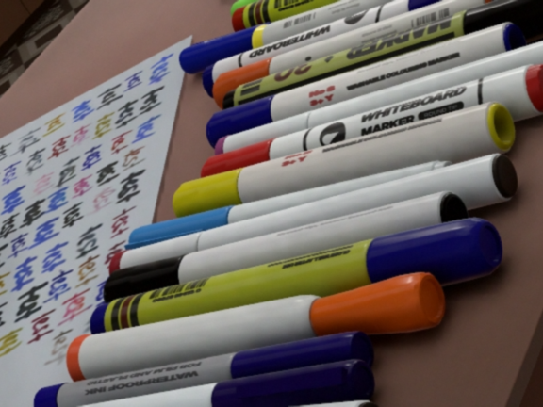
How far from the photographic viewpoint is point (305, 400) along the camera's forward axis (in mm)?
394

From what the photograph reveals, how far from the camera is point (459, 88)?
1.560 ft

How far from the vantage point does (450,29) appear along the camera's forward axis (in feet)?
1.701

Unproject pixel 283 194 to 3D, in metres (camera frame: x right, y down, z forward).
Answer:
(0.004, -0.003, 0.502)

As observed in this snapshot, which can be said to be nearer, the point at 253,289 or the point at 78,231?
the point at 253,289

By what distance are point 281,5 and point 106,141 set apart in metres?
0.100

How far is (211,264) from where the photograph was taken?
0.471 meters

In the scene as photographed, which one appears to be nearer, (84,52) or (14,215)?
(14,215)

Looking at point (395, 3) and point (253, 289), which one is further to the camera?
point (395, 3)

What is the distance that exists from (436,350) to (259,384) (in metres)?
0.049

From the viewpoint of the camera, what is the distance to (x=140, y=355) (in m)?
0.454

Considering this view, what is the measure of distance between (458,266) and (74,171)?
289mm

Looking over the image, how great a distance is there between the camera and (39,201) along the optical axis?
648 millimetres

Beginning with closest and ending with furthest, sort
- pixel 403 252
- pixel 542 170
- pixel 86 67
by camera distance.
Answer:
pixel 403 252 < pixel 542 170 < pixel 86 67

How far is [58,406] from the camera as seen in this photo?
0.466 m

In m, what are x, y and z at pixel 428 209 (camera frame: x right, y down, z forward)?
(0.045, 0.002, 0.424)

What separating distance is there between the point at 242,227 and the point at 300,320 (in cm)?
7.3

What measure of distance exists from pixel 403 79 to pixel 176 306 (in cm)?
12.0

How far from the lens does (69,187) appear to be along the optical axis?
2.105 feet

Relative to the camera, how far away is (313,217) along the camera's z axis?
465mm

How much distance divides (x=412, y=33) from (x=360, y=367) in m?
0.177

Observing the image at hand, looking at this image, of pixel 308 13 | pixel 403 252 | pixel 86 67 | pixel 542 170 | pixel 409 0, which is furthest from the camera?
pixel 86 67

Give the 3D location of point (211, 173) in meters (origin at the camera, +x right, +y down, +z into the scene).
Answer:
(-0.022, -0.011, 0.537)
